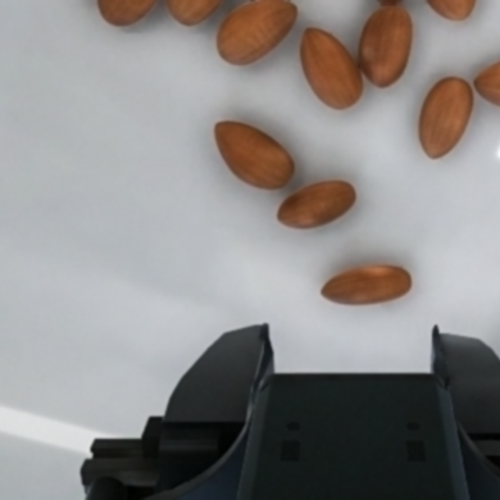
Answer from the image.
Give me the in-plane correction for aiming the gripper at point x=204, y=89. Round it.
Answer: 4 centimeters to the left, 6 centimeters up.
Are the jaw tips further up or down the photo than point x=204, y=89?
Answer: Down.
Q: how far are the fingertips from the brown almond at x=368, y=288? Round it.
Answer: Around 3 centimeters.
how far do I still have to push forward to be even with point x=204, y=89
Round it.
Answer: Around 3 centimeters.
